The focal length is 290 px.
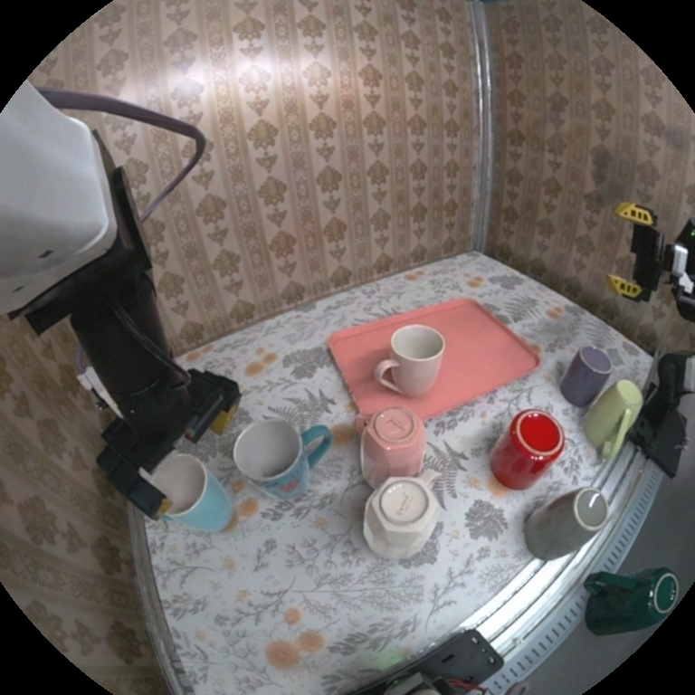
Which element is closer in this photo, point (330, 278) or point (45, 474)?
point (45, 474)

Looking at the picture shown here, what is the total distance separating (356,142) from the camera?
1.897ft

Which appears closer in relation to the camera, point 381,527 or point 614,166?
point 381,527

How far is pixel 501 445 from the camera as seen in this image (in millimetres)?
328

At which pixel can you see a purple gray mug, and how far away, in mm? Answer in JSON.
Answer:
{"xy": [583, 389], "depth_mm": 378}

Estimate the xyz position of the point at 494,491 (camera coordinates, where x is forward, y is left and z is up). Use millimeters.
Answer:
(327, -202, -198)

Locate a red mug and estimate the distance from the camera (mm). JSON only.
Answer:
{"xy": [529, 439], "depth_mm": 295}

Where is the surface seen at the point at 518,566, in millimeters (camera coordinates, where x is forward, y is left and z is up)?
(241, -212, -271)

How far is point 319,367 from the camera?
21.51 inches

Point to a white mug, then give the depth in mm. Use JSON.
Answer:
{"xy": [395, 522], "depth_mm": 223}

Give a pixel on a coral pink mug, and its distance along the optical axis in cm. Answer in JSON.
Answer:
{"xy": [389, 452], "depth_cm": 28.9}

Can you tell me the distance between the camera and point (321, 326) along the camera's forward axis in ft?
2.12

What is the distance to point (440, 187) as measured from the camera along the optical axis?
2.507ft

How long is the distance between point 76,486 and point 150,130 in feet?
2.10

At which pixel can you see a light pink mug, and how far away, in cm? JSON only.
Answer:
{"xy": [415, 373], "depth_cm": 40.6}

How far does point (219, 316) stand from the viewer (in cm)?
66.5

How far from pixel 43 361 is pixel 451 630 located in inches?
27.22

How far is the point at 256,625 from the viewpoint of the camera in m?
0.22

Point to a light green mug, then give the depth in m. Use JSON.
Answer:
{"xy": [622, 398], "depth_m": 0.285}

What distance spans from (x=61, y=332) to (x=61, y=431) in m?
0.20

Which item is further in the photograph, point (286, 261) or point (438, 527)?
point (286, 261)

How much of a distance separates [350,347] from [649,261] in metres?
0.58

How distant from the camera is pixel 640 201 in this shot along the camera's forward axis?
0.38 meters
